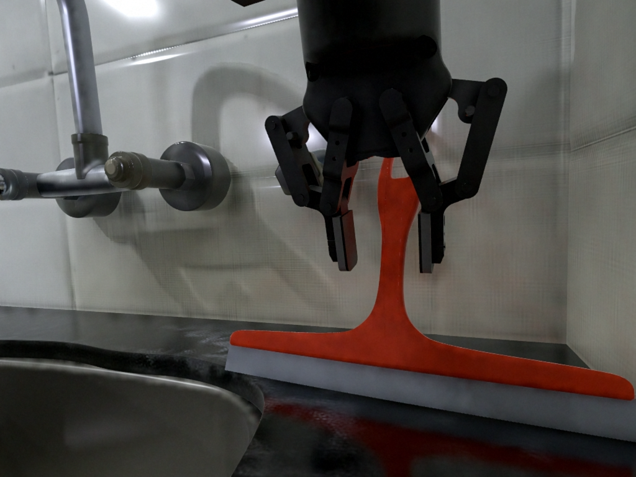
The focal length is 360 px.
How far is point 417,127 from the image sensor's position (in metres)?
0.190

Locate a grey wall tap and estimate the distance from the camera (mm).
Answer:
(79, 185), 340 mm

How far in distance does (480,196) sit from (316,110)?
16.9 cm

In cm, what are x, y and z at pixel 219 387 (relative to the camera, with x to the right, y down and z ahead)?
(-7.7, 11.7, 28.0)

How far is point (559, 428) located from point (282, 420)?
5.68 inches

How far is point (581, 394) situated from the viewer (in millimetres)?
181

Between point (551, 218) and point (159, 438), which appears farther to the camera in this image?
point (159, 438)

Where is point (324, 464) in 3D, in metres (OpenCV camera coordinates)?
(0.003, 0.105, 0.165)

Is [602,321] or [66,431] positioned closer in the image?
[602,321]

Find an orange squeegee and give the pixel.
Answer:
(439, 372)

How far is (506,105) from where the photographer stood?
0.941ft

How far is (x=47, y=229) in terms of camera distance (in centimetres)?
47.3

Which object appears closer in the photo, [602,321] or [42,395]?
[602,321]

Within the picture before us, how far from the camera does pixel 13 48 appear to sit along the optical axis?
0.465 m

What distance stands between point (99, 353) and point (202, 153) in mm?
210

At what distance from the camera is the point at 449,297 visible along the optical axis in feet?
1.030

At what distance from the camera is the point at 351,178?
0.756ft

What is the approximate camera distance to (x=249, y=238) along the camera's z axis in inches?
14.83

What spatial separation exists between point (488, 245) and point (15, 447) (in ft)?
1.665
